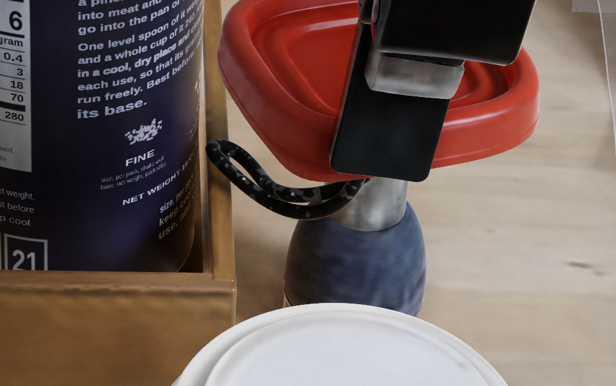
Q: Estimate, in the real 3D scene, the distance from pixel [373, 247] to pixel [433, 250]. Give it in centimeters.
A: 7.3 cm.
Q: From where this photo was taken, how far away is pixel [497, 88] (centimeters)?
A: 45.5 cm.
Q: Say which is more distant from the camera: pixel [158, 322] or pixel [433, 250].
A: Pixel [433, 250].
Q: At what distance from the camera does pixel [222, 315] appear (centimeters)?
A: 55.5 cm.
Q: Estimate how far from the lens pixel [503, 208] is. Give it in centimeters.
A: 67.1 cm.
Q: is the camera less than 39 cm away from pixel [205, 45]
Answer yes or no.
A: No.
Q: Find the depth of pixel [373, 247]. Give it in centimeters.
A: 58.1 cm.
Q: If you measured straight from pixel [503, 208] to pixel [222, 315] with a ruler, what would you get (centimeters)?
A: 15.0 cm.
